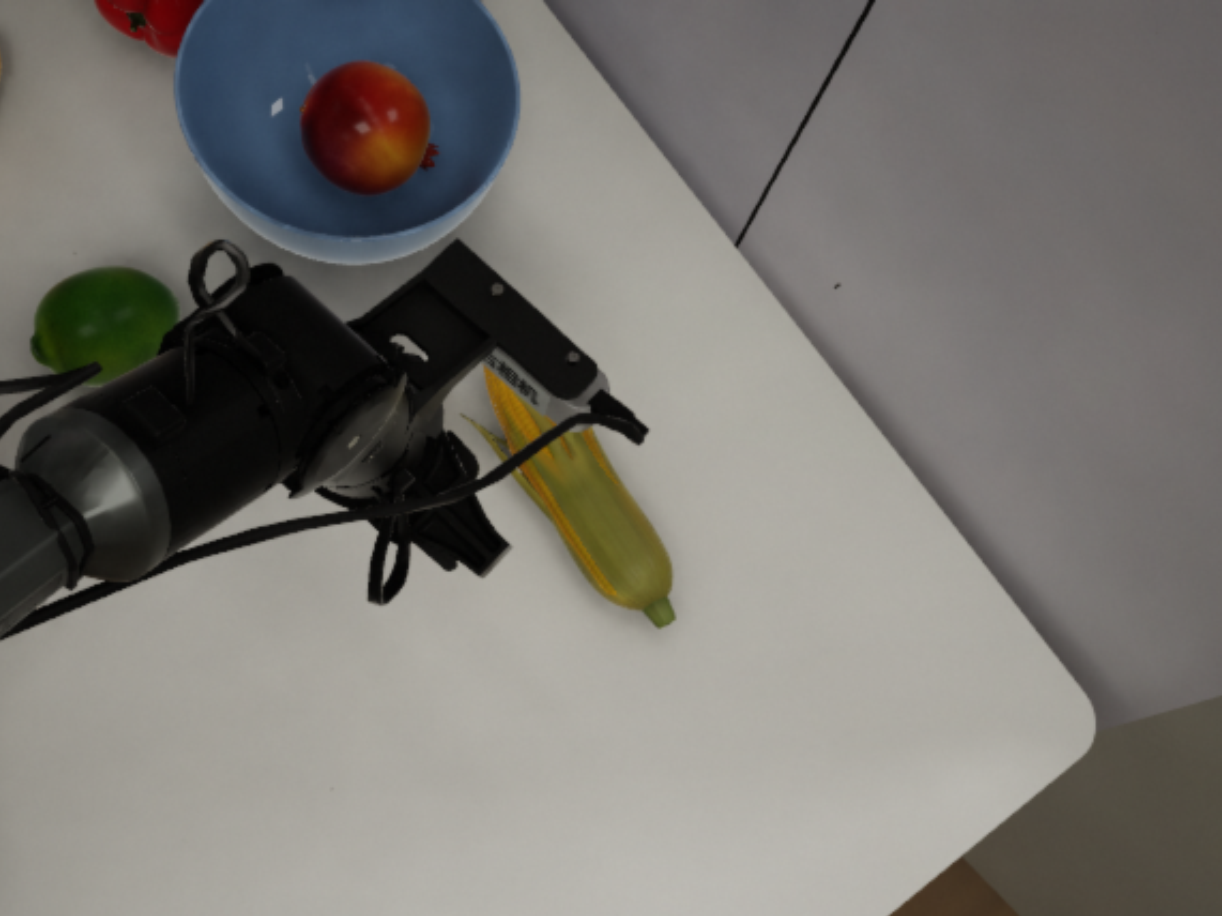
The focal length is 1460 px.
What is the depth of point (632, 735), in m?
0.861
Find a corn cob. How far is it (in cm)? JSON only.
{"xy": [636, 576], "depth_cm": 84.4}
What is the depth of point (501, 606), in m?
0.873
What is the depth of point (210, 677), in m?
0.837
